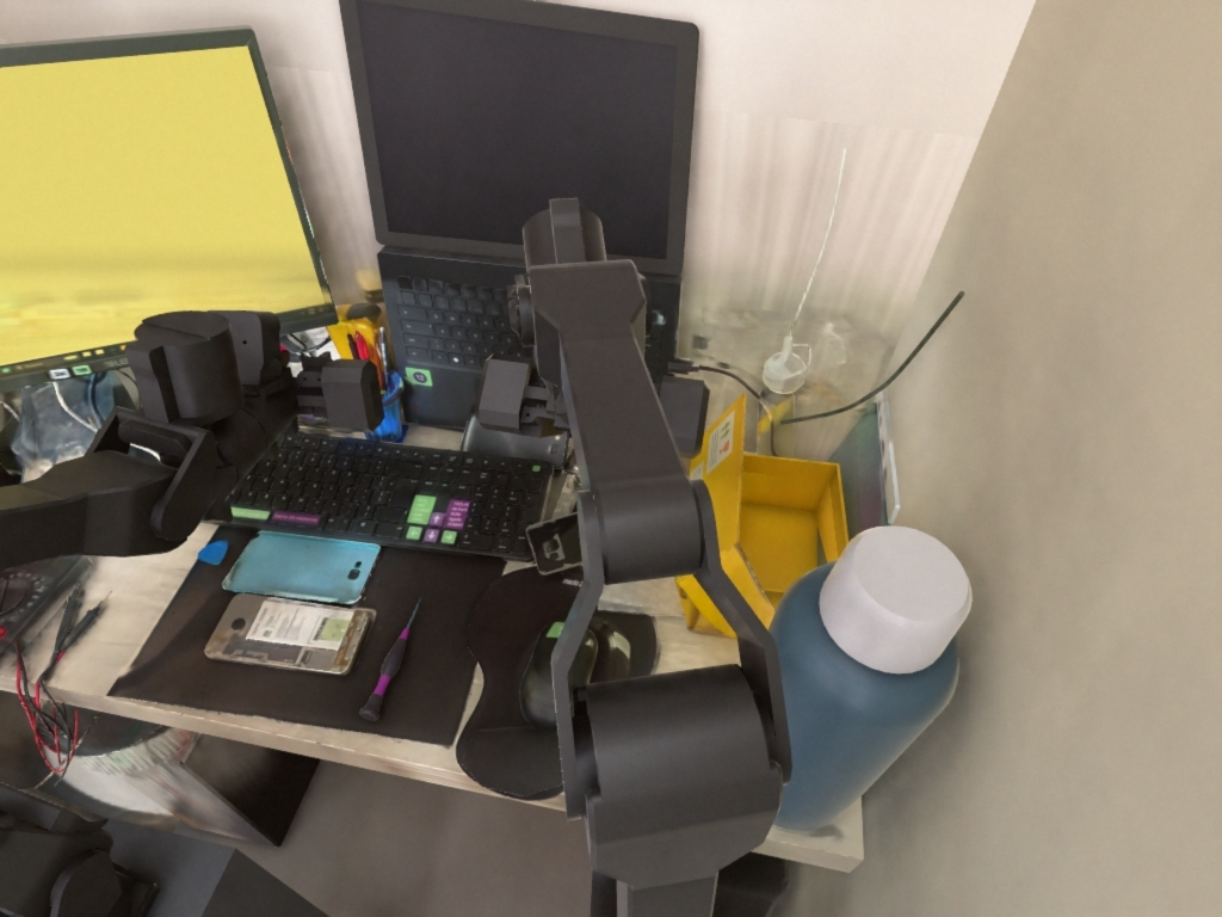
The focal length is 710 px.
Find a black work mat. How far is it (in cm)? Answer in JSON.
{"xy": [431, 700], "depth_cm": 65.9}
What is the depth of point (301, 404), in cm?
61.0
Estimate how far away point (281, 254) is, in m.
0.695
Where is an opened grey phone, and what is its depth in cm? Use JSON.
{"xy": [234, 616], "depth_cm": 70.3}
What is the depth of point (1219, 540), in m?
0.252
